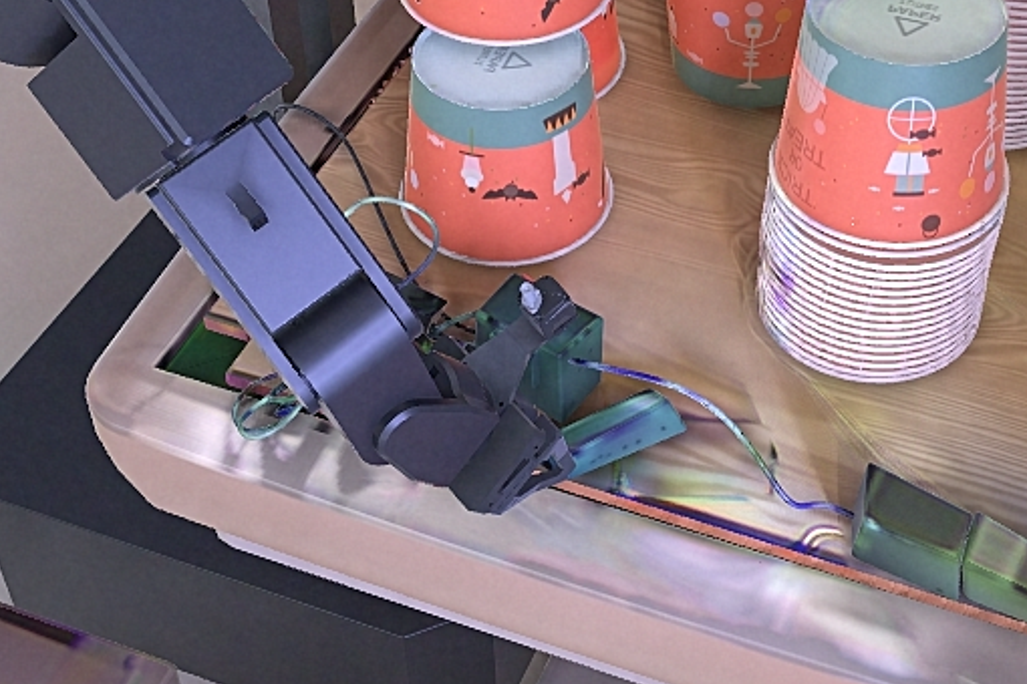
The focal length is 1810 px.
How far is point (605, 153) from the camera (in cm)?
144.2
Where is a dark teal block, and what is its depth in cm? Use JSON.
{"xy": [625, 421], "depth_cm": 120.2}
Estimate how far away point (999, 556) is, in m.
1.12
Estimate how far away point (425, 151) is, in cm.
131.4
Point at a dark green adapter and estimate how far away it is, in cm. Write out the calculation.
Position in the image: (889, 540)
Opposite edges: (935, 593), (971, 515)
Size in the image = √((971 − 935)² + (593 − 515)²) = 86 px
Physical size ≈ 5.4 cm
Depth = focal length × physical size / size in the image = 1810 × 5.4 / 86 = 113.7 cm
